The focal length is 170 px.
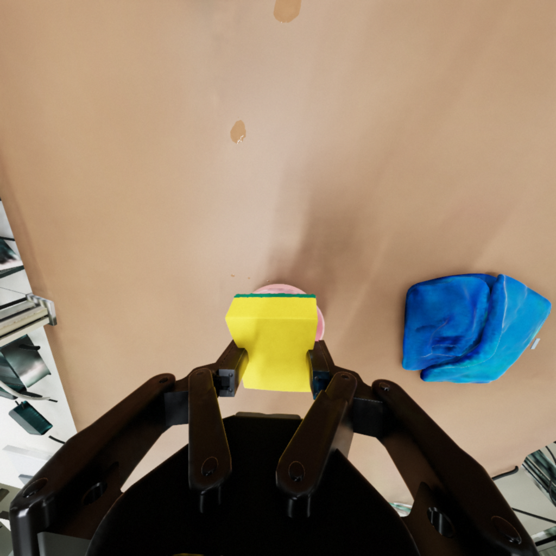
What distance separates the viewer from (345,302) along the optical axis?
297 mm

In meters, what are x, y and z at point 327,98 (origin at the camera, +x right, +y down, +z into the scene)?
(0.057, -0.207, 0.199)

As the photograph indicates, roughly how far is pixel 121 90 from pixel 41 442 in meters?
1.129

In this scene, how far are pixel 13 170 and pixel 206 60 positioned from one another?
1.088 ft

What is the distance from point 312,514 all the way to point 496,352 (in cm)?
39.8

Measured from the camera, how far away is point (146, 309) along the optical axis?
0.337m

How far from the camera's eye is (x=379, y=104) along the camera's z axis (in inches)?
7.79

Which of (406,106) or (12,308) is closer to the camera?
(406,106)

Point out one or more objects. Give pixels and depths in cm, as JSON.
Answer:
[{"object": "blue cloth", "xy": [481, 328], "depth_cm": 26.4}]

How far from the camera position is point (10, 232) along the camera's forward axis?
31.1 cm

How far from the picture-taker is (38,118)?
230 millimetres

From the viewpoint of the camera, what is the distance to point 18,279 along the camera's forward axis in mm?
350

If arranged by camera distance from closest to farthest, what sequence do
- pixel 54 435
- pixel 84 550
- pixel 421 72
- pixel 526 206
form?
pixel 84 550 < pixel 421 72 < pixel 526 206 < pixel 54 435

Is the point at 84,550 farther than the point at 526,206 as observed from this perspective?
No

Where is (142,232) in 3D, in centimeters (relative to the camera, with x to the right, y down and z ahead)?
(-21.8, -7.3, 27.9)

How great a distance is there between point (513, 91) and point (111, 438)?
1.400 ft

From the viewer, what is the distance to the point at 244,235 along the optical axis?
0.267 meters

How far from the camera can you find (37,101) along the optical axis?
0.223 m
